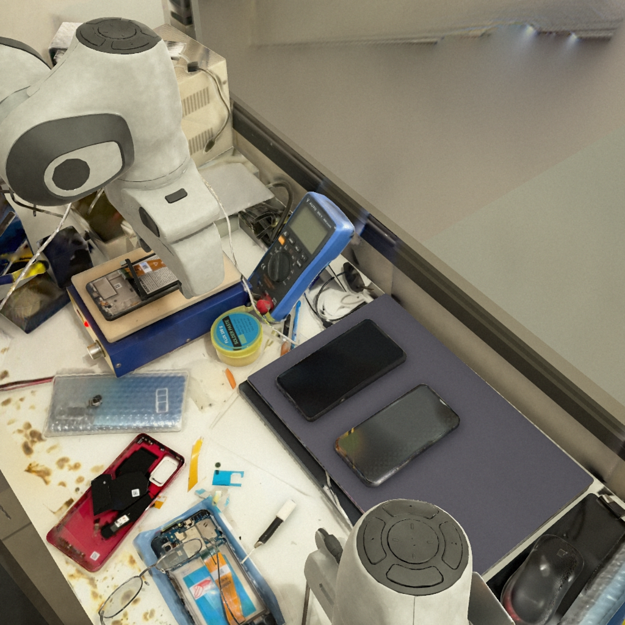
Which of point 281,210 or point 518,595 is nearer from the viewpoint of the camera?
point 518,595

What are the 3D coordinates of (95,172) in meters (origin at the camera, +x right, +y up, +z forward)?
(-0.187, 0.121, 0.669)

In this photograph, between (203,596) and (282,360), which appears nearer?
(203,596)

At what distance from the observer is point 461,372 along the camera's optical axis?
97.9 centimetres

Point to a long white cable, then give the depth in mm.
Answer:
(44,245), 993 mm

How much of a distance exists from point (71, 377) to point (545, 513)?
60.5cm

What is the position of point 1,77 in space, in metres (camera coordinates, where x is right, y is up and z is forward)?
(-0.268, 0.202, 0.667)

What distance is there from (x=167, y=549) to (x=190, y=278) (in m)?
0.307

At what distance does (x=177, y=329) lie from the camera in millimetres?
994

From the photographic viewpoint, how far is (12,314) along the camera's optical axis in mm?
1068

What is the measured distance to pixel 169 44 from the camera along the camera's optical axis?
3.535ft

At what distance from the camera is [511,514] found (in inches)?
33.64

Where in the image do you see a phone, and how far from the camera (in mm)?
(389, 436), 904 mm

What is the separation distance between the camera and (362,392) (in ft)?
3.144

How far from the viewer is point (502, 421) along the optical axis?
36.71 inches

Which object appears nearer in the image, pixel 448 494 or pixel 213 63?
pixel 448 494

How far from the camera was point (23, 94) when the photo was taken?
650 mm

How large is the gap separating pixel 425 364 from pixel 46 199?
51.8 cm

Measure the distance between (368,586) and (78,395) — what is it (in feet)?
2.017
